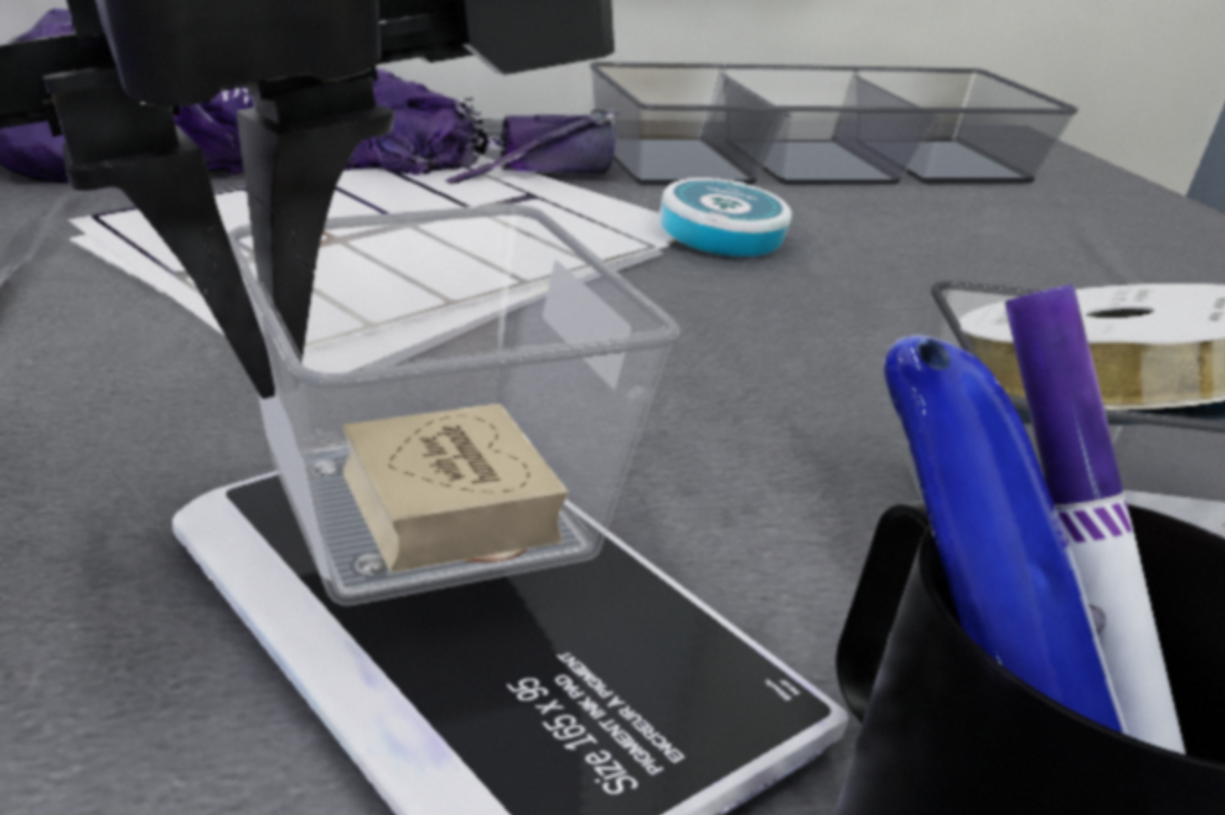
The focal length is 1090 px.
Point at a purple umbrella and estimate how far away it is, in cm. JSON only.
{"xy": [431, 115], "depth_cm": 72.0}
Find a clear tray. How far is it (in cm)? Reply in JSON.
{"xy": [796, 122], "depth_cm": 74.0}
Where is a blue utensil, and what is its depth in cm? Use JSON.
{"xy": [994, 580], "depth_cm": 21.5}
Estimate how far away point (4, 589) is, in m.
0.357
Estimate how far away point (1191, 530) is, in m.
0.236
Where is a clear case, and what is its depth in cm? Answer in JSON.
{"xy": [396, 428], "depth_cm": 25.9}
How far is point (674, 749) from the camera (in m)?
0.290
